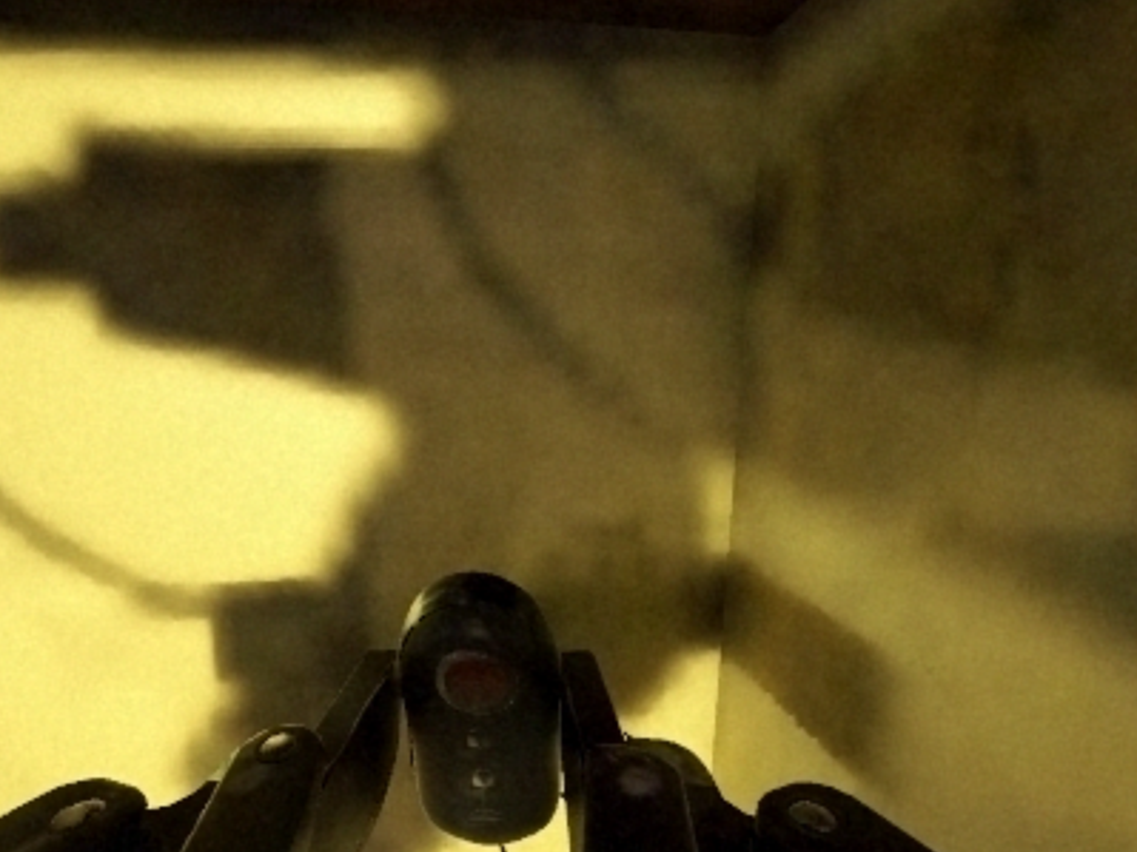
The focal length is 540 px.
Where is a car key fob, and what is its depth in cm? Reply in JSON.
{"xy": [491, 648], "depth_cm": 9.7}
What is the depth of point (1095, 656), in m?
0.064
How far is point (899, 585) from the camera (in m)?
0.092
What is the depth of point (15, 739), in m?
0.134
